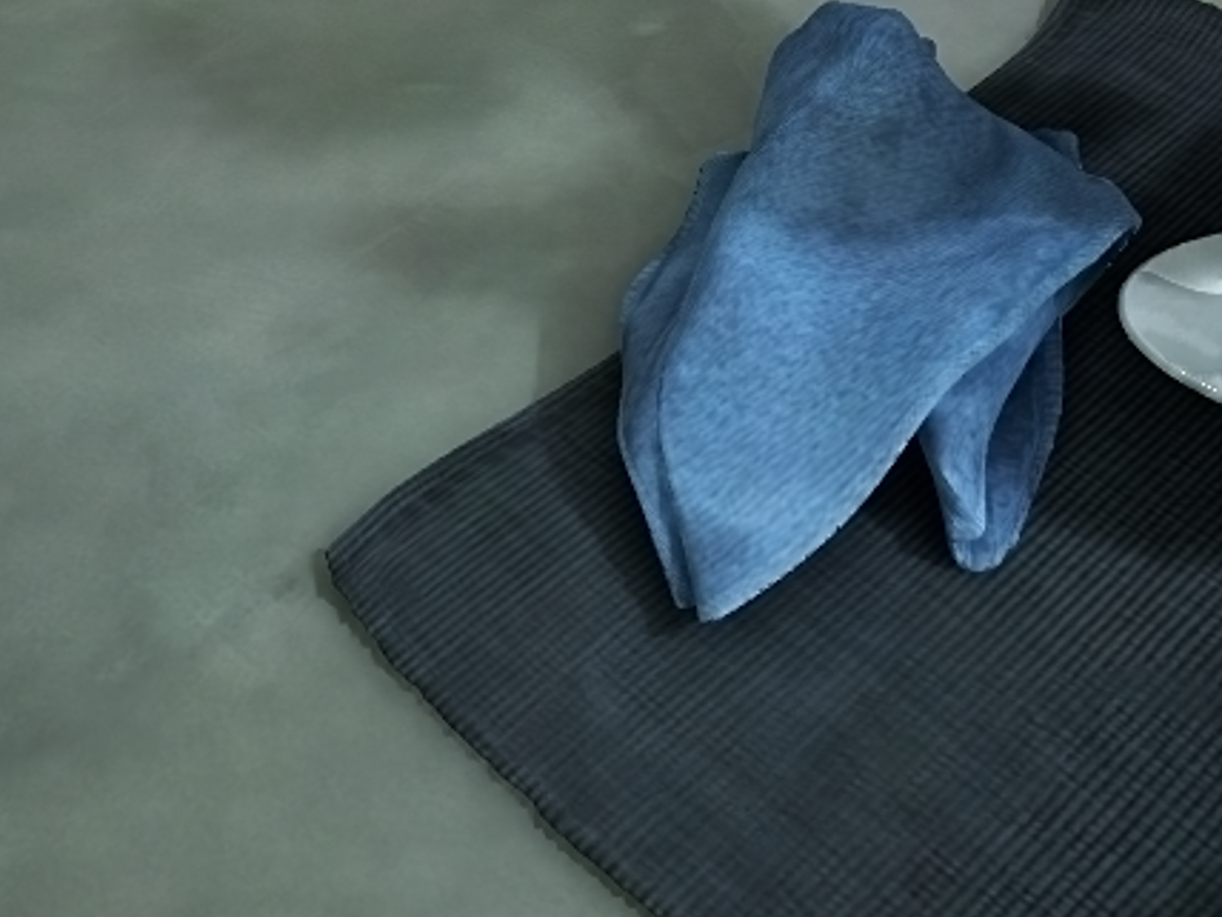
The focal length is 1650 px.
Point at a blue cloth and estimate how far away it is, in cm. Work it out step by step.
Location: (840, 224)
Edge pixels: (671, 238), (1046, 465)
Size in pixels = √((1046 - 671)² + (465 - 238)²) = 438 px
True size ≈ 11.5 cm
Distance = focal length × true size / size in pixels = 1650 × 11.5 / 438 = 43.3 cm
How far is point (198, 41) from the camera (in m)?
0.557
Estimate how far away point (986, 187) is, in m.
0.412
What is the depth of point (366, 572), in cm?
38.0
